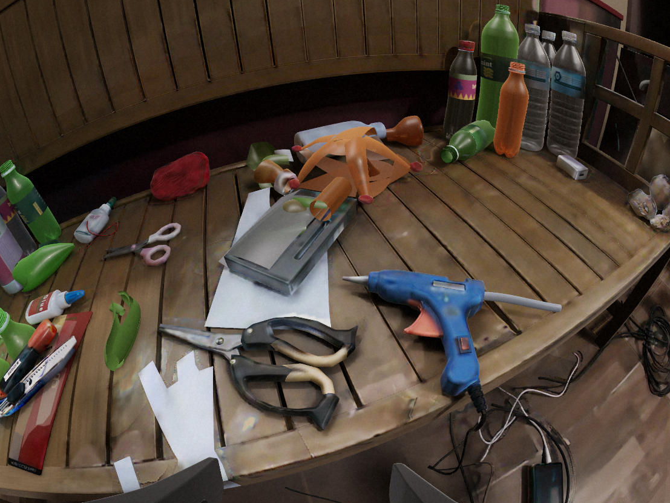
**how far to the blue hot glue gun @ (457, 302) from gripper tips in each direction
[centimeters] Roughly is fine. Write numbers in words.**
Right by eleven centimetres, up by two centimetres, forward by sixteen centimetres

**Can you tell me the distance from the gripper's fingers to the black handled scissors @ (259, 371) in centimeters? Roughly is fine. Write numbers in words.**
Fifteen centimetres

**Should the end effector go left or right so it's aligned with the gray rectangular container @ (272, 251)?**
Left

